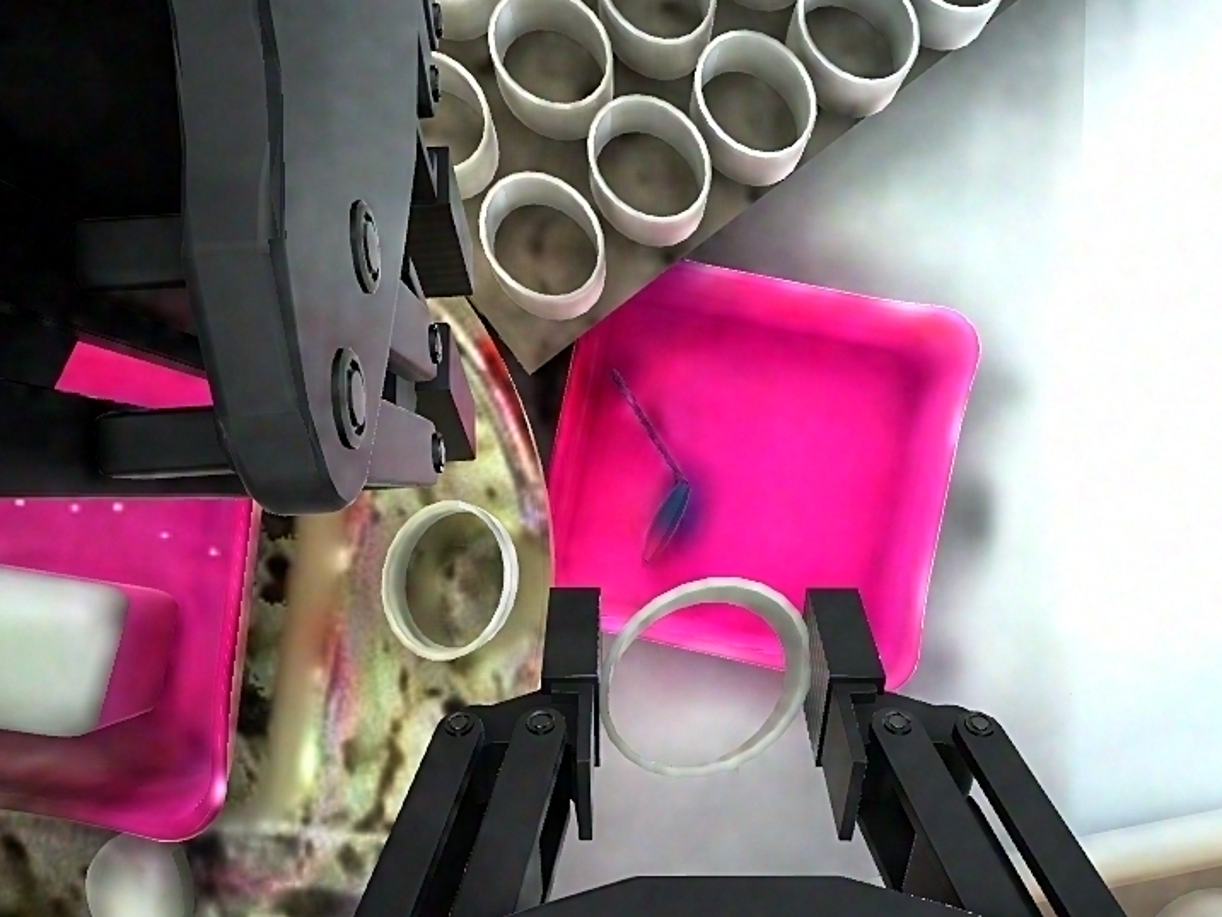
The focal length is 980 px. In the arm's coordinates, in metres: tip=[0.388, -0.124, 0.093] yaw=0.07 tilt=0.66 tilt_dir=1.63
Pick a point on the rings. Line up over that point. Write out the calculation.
Rings: at (645, 55)
Going straight down, the gripper lands at: (662, 610)
Error right in the image ~ -0.006 m
Error up in the image ~ 0.141 m
Image right, in the arm's axes = (cos(yaw), sin(yaw)) = (cos(0.07), sin(0.07)) = (0.998, 0.070)
Image up, in the arm's axes = (-sin(yaw), cos(yaw)) = (-0.070, 0.998)
Move = error right * image right + error up * image up = -0.006 * (0.998, 0.070) + 0.141 * (-0.070, 0.998) = (-0.016, 0.140) m
New position = tip + move = (0.388, -0.124) + (-0.016, 0.140) = (0.372, 0.016) m
Length of the move = sqrt((-0.016)**2 + 0.140**2) = 0.141 m
Lined up before moving (within 0.02 m)? 0.141 >= 0.02, so no
